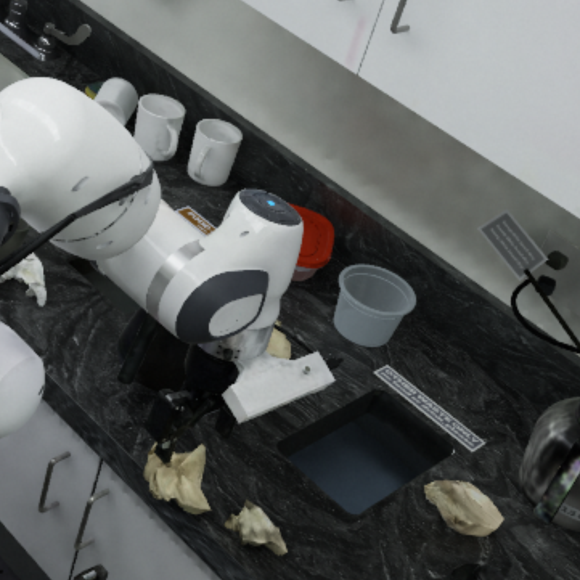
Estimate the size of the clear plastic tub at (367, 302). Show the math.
Actual size ≈ 10.8 cm
Opposite edges: (337, 301), (411, 311)
Size in the image = √((411 − 337)² + (311 − 301)²) = 75 px
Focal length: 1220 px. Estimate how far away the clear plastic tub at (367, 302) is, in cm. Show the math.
Depth = focal length × actual size / size in the image = 1220 × 10.8 / 75 = 175.7 cm
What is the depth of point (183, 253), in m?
1.179
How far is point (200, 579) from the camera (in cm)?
149.7
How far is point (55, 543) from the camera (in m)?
1.717
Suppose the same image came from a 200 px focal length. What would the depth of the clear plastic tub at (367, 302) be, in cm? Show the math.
Depth = focal length × actual size / size in the image = 200 × 10.8 / 75 = 28.8 cm
